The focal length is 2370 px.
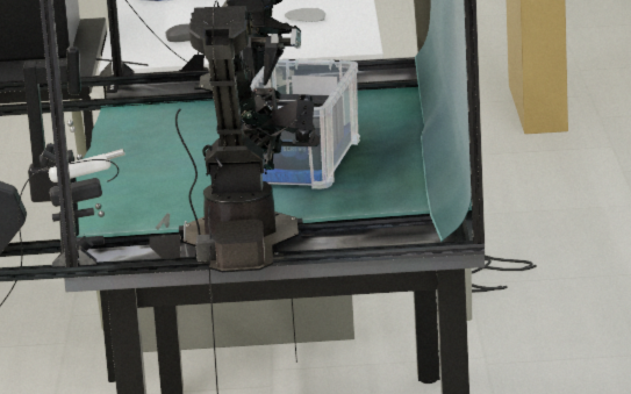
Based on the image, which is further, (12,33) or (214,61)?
(12,33)

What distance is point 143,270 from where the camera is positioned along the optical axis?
4159mm

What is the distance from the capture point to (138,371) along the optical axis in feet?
14.035

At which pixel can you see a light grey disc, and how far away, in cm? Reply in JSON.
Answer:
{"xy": [306, 15], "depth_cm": 573.4}

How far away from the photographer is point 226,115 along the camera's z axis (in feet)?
13.459

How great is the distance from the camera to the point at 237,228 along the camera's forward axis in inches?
162.39

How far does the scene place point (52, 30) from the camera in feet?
13.157

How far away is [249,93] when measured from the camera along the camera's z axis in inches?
167.71

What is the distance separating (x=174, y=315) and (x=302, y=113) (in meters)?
1.154

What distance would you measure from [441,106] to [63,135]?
3.201 ft

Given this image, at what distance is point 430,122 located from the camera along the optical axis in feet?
15.701

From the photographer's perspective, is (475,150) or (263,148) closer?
(475,150)

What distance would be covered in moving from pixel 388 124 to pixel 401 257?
29.86 inches

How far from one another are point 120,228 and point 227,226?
316mm

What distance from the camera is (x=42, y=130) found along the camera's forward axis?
15.262 ft

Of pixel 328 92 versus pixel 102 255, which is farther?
pixel 328 92

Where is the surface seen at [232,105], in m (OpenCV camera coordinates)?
(-0.142, -0.158, 4.092)

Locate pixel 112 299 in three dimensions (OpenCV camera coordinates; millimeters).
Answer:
(-362, 182, 4230)
